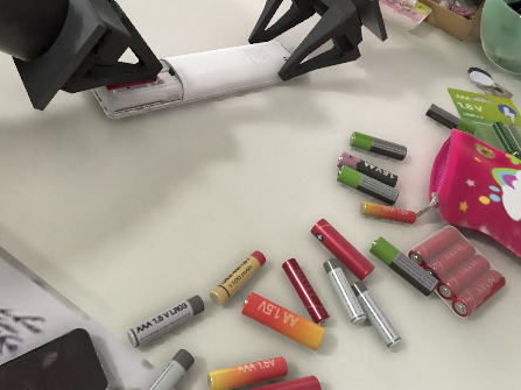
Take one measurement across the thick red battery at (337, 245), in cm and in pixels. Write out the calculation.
Real size ≈ 4.9 cm
Edges: (315, 223), (369, 275)
Size in pixels = √((369 - 315)² + (275 - 223)²) = 75 px
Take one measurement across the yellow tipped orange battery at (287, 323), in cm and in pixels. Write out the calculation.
Real size ≈ 4.9 cm
Edges: (244, 301), (321, 340)
Size in pixels = √((321 - 244)² + (340 - 301)²) = 86 px
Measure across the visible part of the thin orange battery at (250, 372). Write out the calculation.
Real size ≈ 4.3 cm
Edges: (207, 382), (286, 365)
Size in pixels = √((286 - 207)² + (382 - 365)²) = 81 px
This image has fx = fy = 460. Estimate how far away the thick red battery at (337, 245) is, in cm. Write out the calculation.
Depth = focal length × real size / size in pixels = 460 × 4.9 / 75 = 30.1 cm
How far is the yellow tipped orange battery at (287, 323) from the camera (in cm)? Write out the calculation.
Depth = focal length × real size / size in pixels = 460 × 4.9 / 86 = 26.2 cm
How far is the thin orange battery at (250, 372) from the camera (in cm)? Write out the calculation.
Depth = focal length × real size / size in pixels = 460 × 4.3 / 81 = 24.4 cm
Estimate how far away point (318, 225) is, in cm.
31.8
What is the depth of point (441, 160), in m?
0.419
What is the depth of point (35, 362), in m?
0.219
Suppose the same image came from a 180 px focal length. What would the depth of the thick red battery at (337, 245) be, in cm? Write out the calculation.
Depth = focal length × real size / size in pixels = 180 × 4.9 / 75 = 11.8 cm
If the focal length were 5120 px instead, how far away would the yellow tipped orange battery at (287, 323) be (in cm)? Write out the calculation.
Depth = focal length × real size / size in pixels = 5120 × 4.9 / 86 = 291.7 cm
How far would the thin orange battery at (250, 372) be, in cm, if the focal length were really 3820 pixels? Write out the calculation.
Depth = focal length × real size / size in pixels = 3820 × 4.3 / 81 = 202.8 cm
